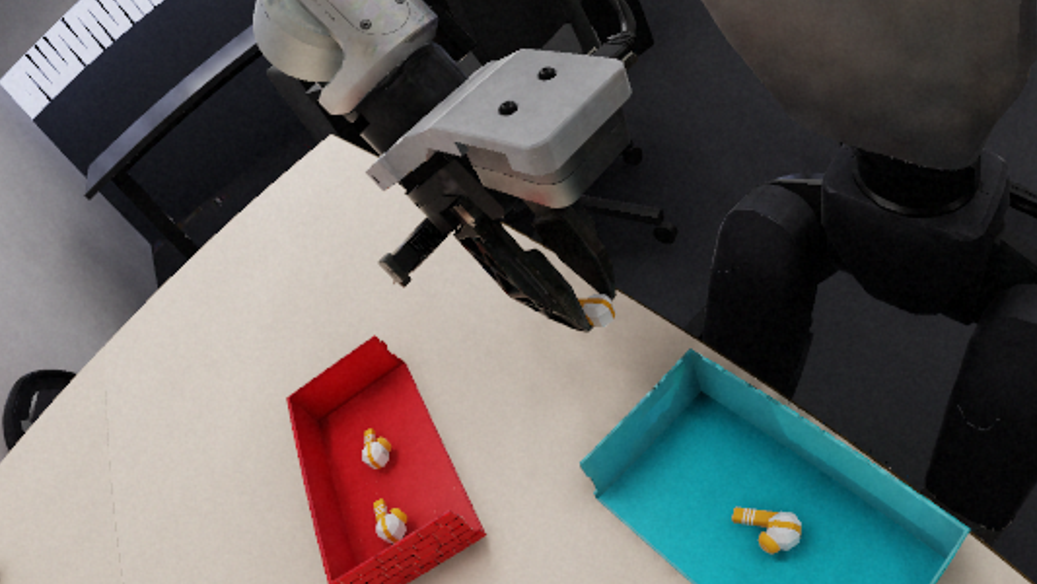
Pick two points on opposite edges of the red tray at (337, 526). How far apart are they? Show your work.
Actual size ≈ 8.3 cm
Edges: (307, 500), (441, 438)
Size in the image = √((441 - 307)² + (500 - 438)²) = 148 px
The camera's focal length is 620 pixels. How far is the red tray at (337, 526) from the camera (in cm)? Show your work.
Distance = focal length × actual size / size in the image = 620 × 8.3 / 148 = 34.8 cm
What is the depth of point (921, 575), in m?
0.19
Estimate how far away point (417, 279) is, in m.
0.46
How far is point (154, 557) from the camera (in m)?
0.41
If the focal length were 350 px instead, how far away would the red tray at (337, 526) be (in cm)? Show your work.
Distance = focal length × actual size / size in the image = 350 × 8.3 / 148 = 19.6 cm
